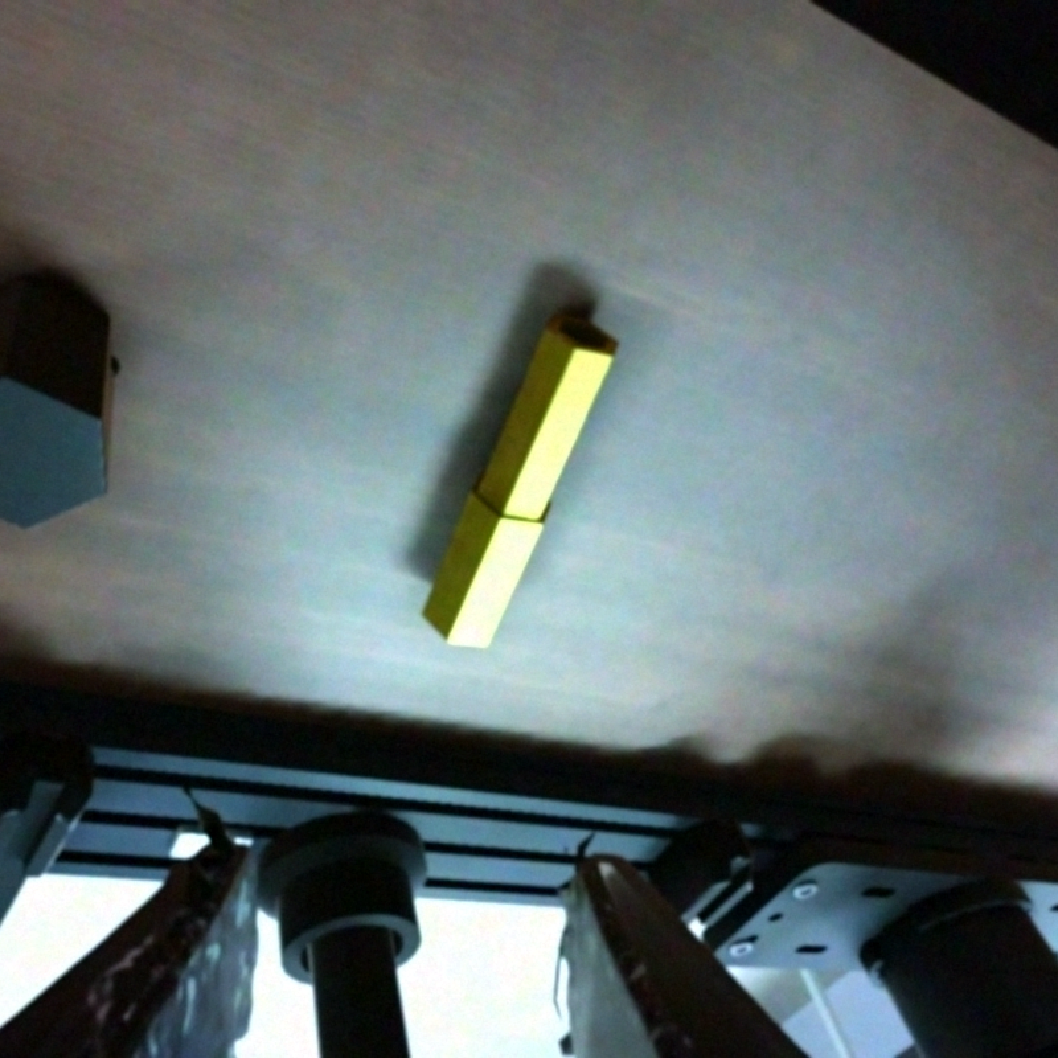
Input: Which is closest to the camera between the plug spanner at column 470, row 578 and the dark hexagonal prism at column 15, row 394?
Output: Closer: the dark hexagonal prism
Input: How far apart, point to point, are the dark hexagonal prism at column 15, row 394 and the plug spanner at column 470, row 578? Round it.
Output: Best guess: 12 centimeters.
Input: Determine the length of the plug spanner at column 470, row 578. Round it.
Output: It comes to about 9 centimeters.
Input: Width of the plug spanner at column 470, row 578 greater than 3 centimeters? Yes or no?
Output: No
